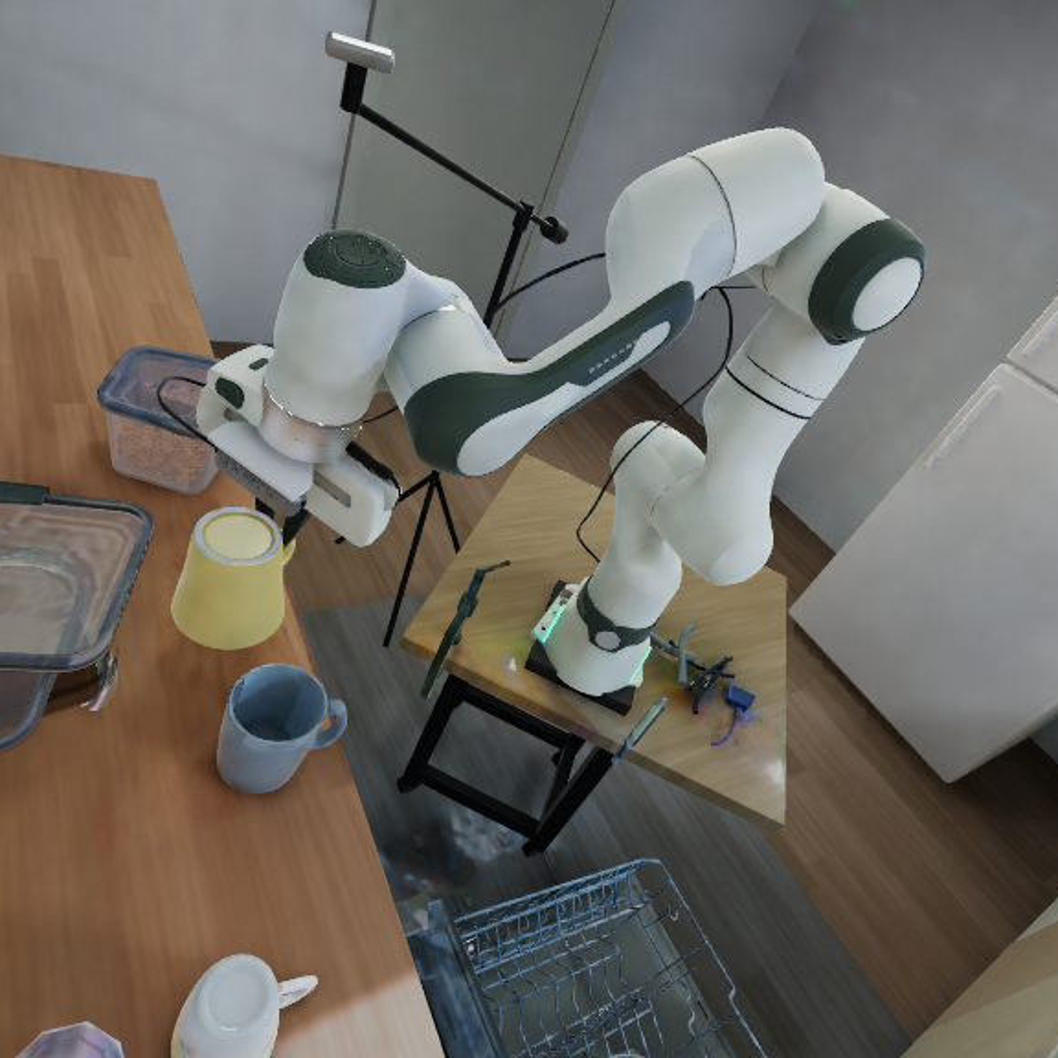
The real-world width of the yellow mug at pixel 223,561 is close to 9.5 cm.
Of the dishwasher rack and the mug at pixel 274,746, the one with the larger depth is the dishwasher rack.
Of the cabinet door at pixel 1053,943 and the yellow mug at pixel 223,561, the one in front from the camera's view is the yellow mug.
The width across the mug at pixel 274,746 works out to 12.1 cm.
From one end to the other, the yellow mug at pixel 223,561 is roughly 13.9 cm.
